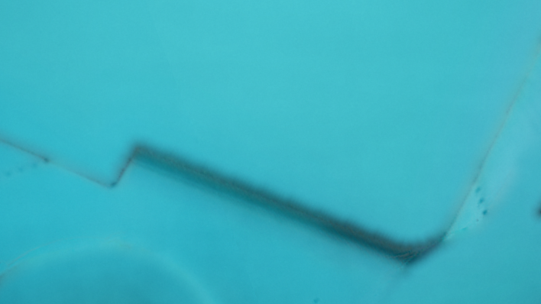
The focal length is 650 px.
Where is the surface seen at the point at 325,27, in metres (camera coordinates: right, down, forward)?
(0.013, -0.029, 0.152)

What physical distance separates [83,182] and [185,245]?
28 mm

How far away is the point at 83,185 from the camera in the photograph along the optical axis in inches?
6.00

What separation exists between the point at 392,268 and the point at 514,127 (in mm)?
46

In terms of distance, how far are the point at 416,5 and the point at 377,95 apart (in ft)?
0.075

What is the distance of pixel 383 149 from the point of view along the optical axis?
0.519 ft

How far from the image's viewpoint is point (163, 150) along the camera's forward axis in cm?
15.3

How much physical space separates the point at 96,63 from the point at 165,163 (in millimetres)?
28

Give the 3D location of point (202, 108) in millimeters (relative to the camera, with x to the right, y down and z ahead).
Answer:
(-16, -10, 152)

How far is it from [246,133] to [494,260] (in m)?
0.072

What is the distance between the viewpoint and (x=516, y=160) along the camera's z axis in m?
0.162

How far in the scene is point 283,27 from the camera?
151 millimetres

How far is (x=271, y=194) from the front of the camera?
15.7 cm

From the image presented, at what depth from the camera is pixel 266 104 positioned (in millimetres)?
153

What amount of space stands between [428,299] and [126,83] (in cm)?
9.2

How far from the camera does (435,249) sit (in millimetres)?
164

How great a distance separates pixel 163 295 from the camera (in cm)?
15.9

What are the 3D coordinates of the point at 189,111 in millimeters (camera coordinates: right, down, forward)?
(-19, -10, 152)
